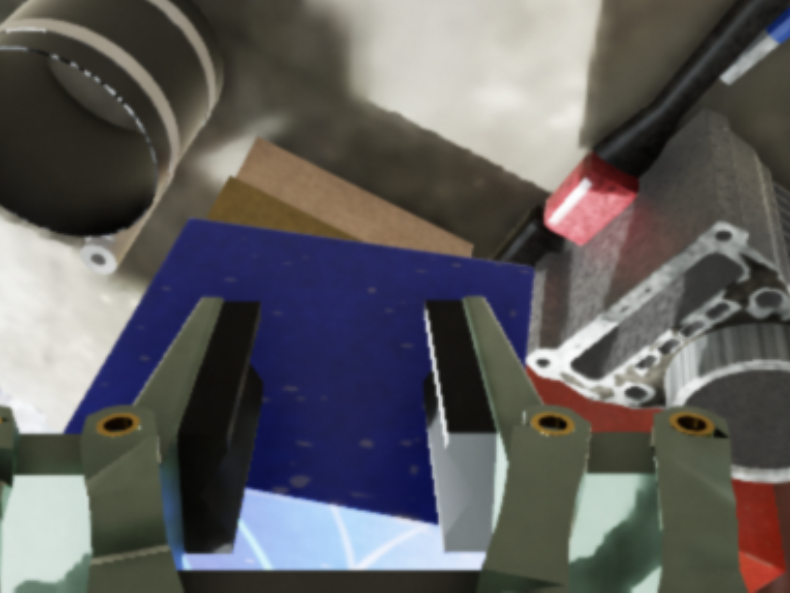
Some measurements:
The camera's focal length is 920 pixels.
(1) what correction lines the end effector up with the thin rod? horizontal and vertical
Use inches. Roughly is fine. Leave out the unit. Count right and down as positive.
Solution: [6, -2]
(2) Is the gripper to the left of the brown box @ 271,164 in the image?
Solution: nope
(3) What's the remaining forward stroke to the thin rod, in inches? Roughly is fine. Leave out the unit.
Solution: 7
(4) how far ahead along the gripper direction is the brown box @ 271,164
Use inches. Roughly is fine. Leave out the unit.
Solution: 10
